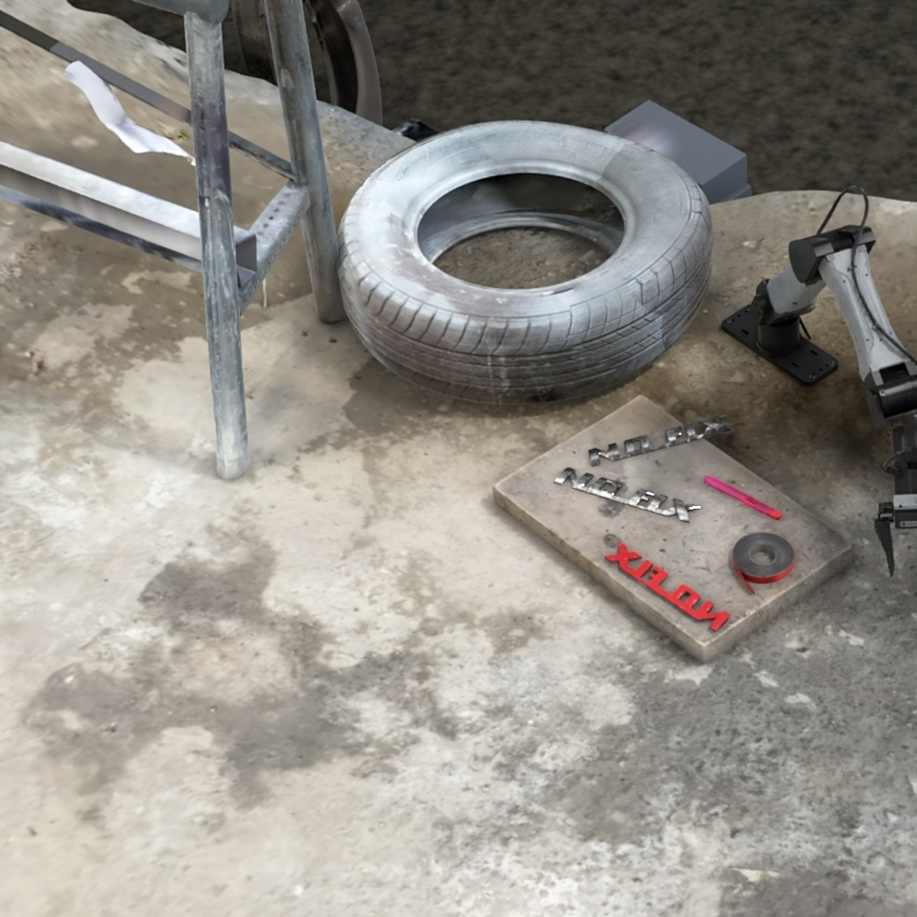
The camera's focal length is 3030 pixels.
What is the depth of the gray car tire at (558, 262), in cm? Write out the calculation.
Real size ≈ 57.6 cm
Edge pixels: (337, 262), (712, 262)
Size in pixels = 712 − 337 = 375 px
Distance from the camera = focal length × real size ÷ size in pixels = 3030 × 57.6 ÷ 375 = 465.4 cm
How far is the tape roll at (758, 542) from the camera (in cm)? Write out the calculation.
Real size ≈ 9.1 cm
Edge pixels: (736, 572), (789, 543)
Size in pixels = √((789 − 736)² + (572 − 543)²) = 60 px
Distance from the camera = focal length × real size ÷ size in pixels = 3030 × 9.1 ÷ 60 = 459.6 cm
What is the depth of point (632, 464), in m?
4.468
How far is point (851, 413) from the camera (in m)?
4.560
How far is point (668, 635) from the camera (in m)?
4.260
